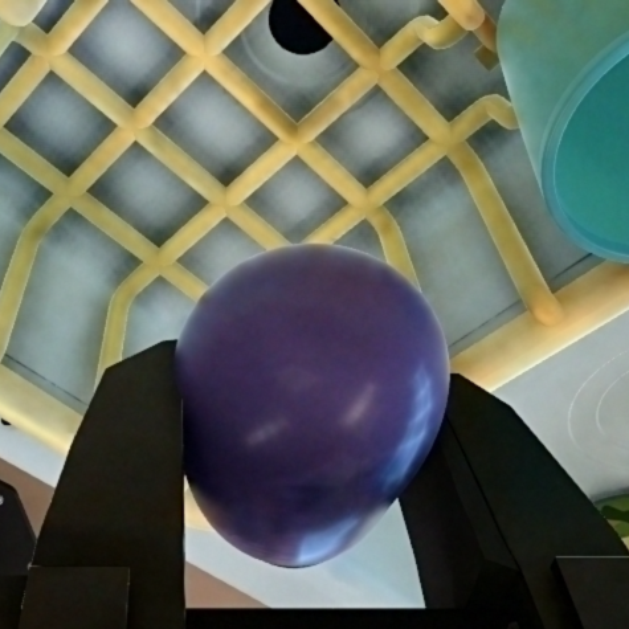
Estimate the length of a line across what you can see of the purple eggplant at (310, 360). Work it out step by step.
Actual size ≈ 4.7 cm
Edge pixels: (298, 243), (331, 558)
Apparent size = √((331 − 298)² + (558 − 243)²) = 317 px
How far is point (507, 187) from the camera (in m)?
0.183
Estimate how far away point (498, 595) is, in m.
0.096
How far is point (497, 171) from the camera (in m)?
0.188
